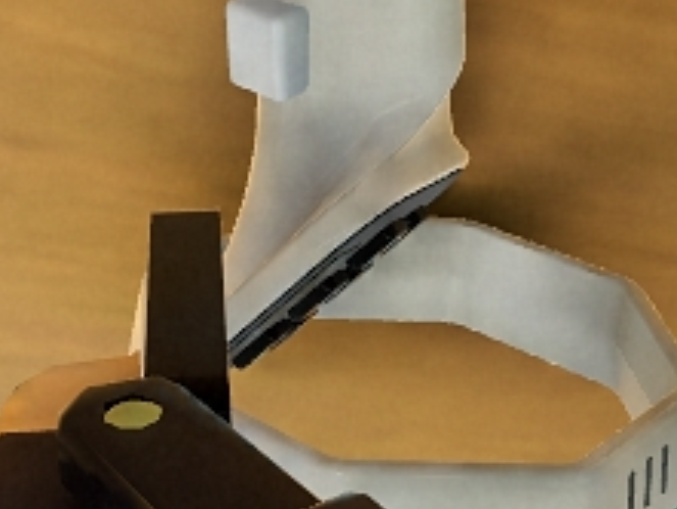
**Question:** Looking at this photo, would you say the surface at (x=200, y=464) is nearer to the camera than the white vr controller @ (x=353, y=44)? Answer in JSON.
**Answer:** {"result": true}

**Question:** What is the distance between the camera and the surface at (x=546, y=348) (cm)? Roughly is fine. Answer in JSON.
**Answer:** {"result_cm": 29}

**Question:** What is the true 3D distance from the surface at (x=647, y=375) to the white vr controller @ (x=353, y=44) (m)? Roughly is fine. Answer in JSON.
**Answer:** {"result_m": 0.08}

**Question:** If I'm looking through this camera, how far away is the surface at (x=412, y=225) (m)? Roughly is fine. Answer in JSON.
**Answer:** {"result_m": 0.27}

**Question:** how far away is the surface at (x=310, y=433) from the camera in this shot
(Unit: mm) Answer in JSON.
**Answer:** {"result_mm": 329}

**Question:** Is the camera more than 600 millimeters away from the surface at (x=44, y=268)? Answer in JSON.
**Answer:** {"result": false}

